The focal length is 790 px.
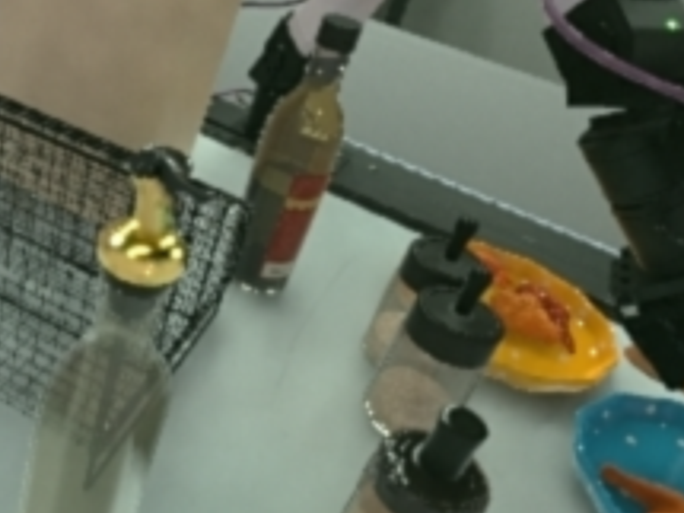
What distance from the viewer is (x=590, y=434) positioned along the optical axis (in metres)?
0.71

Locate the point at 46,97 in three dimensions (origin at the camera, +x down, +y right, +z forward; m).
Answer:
(-0.143, -0.264, 0.654)

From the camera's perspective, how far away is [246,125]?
0.96 meters

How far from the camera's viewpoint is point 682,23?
62.1 centimetres

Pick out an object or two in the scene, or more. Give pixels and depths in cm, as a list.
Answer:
- soy sauce bottle [297, 122]: 63.1 cm
- glass bottle [68, 495]: 32.8 cm
- blue plate [676, 428]: 75.6 cm
- yellow plate [593, 348]: 81.2 cm

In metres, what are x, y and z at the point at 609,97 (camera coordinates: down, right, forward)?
(-0.108, 0.162, 0.596)

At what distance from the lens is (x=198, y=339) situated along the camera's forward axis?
641mm

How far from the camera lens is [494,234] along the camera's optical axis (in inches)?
37.72

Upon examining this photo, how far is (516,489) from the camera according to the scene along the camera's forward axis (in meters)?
0.64

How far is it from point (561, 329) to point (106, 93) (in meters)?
0.45

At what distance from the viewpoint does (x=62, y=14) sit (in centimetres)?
60.8

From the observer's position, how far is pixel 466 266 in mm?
657
